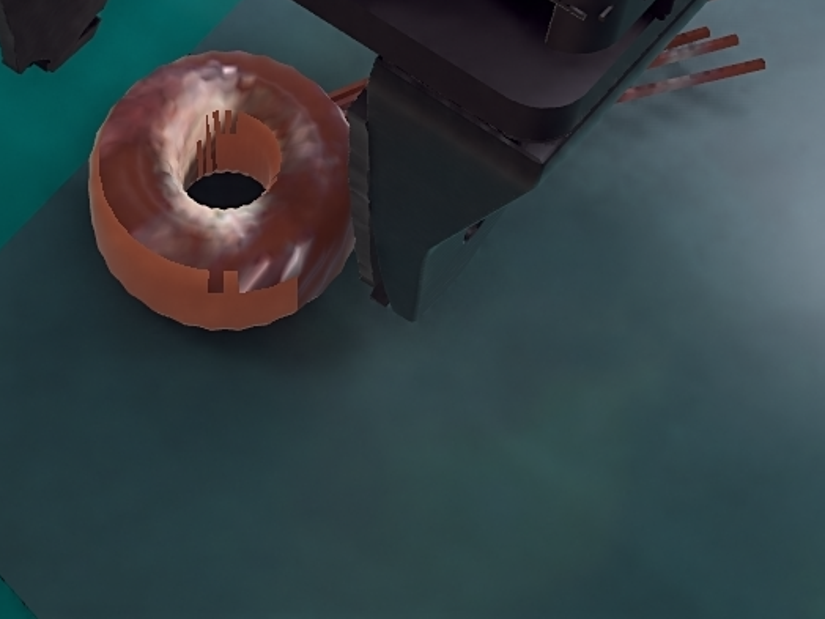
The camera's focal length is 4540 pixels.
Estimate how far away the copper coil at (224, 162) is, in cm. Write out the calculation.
Physical size ≈ 3.4 cm
Edges: (211, 330), (234, 50)
Apparent size = √((234 − 211)² + (330 − 50)²) = 281 px
Depth = focal length × physical size / apparent size = 4540 × 3.4 / 281 = 54.9 cm
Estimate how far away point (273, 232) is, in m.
0.532
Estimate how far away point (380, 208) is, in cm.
49.0
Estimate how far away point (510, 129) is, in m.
0.448
